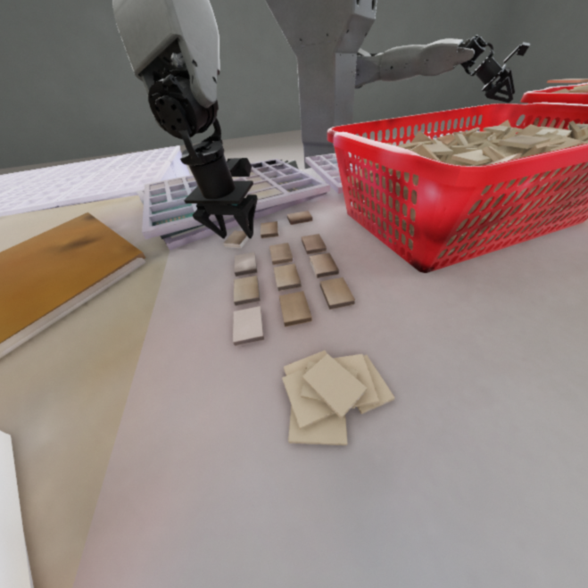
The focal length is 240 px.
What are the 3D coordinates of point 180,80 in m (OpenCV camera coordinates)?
(-0.138, -0.262, 0.287)

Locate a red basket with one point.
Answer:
(434, 228)

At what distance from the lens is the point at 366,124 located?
0.47 meters

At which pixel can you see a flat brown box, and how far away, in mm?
(52, 280), 427 mm

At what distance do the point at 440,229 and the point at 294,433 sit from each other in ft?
0.96

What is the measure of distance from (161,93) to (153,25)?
0.07 meters

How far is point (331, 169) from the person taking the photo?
0.75 meters

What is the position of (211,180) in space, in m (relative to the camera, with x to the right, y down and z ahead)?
(-0.126, -0.174, 0.364)

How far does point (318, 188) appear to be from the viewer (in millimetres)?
560

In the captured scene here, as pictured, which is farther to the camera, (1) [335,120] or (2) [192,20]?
(1) [335,120]

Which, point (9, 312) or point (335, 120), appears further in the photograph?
point (335, 120)

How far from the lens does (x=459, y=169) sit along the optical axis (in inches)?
8.85

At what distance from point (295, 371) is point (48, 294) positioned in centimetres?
43.0

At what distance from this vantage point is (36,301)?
15.38 inches

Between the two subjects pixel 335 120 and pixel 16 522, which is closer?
pixel 16 522

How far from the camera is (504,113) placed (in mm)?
520

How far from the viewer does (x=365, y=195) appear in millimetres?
425

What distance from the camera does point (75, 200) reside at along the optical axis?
899mm

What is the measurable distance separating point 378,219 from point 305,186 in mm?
269
